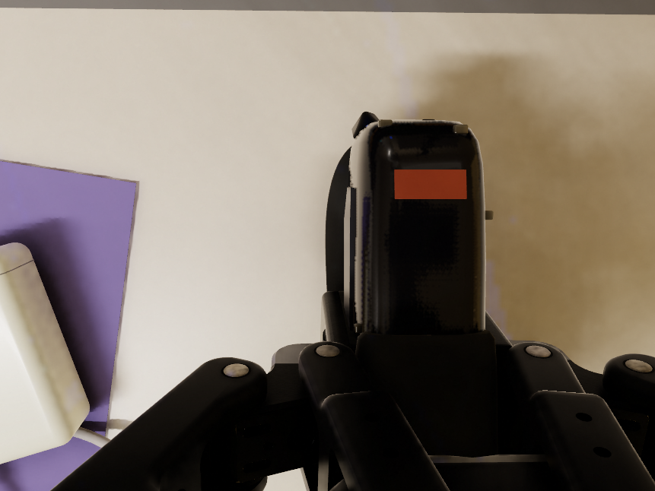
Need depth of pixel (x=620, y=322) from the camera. 22.9 centimetres
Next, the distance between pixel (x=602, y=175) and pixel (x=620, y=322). 5.6 centimetres
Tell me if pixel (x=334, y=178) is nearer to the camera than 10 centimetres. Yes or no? no
